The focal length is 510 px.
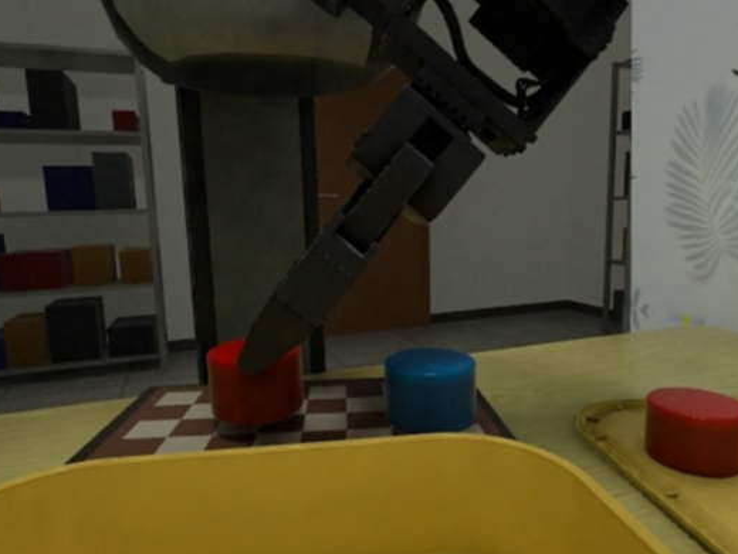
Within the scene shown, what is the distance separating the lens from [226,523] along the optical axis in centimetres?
22.3

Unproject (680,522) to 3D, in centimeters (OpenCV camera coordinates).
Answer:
(16.1, 12.7, 26.3)

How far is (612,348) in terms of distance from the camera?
0.587 metres

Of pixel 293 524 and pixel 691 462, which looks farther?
pixel 691 462

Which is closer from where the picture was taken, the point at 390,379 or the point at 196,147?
the point at 390,379

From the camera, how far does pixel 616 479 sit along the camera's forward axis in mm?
308

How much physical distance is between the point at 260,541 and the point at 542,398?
0.294m

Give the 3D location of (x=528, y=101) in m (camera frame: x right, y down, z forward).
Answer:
(0.091, -0.099, 0.292)

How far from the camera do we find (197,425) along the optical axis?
1.007 feet

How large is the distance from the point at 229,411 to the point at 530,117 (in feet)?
0.777

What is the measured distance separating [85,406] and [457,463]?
36.5cm

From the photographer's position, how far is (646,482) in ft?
0.960

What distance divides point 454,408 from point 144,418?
194 millimetres

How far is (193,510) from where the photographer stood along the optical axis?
0.726 ft

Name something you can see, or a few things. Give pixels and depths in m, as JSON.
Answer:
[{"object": "blue cylinder", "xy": [427, 388], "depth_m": 0.279}, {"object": "red cylinder", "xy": [686, 424], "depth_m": 0.295}]

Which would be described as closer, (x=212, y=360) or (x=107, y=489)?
(x=107, y=489)

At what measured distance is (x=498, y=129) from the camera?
27.7 centimetres

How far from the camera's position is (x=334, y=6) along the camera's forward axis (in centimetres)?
28.3
